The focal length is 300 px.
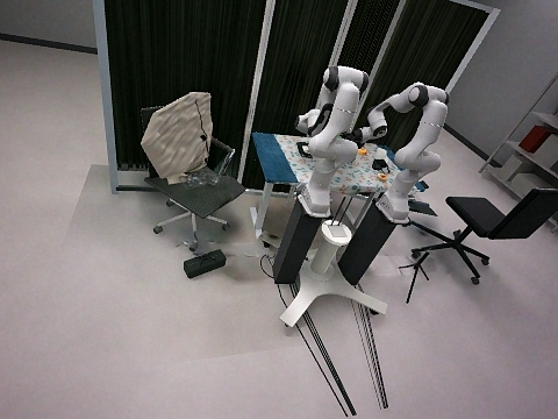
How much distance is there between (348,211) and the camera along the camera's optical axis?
9.645ft

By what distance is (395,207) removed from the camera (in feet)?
5.696

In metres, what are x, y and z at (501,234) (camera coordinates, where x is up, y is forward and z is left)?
(-0.188, 2.297, -1.668)

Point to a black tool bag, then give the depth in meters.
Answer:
(201, 264), 1.999 meters

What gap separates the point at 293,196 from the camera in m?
2.871

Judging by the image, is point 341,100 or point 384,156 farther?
point 384,156

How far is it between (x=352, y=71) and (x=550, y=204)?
72.49 inches

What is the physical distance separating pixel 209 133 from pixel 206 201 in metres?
0.506

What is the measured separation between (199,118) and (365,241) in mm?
1361

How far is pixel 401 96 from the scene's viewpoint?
1.713 metres

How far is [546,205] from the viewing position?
2162 millimetres

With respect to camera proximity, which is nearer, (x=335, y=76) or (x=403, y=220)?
(x=335, y=76)

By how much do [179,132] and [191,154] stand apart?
0.183 meters

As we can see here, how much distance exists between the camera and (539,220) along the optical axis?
228.8 centimetres

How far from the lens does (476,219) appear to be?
2453 mm

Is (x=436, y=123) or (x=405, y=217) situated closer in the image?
(x=436, y=123)

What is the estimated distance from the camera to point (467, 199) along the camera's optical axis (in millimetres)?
2673

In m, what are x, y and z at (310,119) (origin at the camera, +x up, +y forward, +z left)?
(0.531, 1.778, -0.187)

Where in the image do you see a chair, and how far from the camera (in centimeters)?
(546,199), 210.9 centimeters
